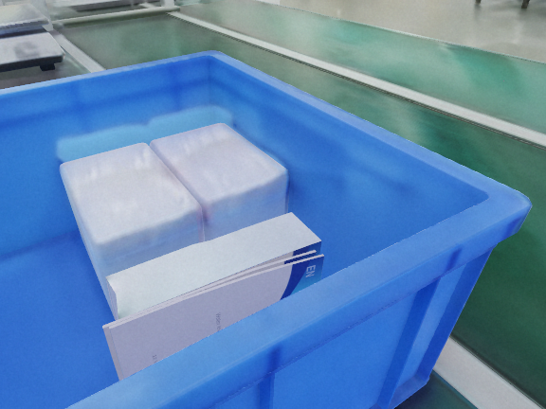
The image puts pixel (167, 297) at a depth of 22.6 centimeters.
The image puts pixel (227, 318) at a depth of 25.1 centimeters.
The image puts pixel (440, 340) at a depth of 27.5 centimeters.
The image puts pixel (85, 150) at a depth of 38.7 centimeters.
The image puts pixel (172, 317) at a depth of 22.7 centimeters.
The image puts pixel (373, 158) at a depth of 27.2 centimeters.
